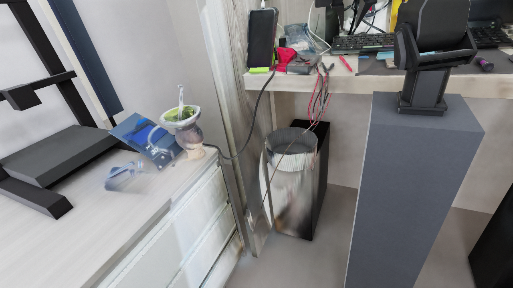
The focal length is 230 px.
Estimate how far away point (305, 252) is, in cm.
99.7
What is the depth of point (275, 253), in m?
1.009
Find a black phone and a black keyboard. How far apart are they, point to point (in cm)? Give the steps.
Black phone: pixel (260, 35), depth ≈ 66.2 cm
Black keyboard: pixel (386, 43), depth ≈ 68.6 cm
Gap in the image plane ≈ 37.4 cm
Depth gap = 68.6 - 66.2 = 2.4 cm
Distance = sqrt(gap in the image plane^2 + depth gap^2) = sqrt(37.4^2 + 2.4^2) = 37.5 cm
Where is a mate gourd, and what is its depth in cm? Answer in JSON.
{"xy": [190, 138], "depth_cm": 61.9}
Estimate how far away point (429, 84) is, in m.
0.341
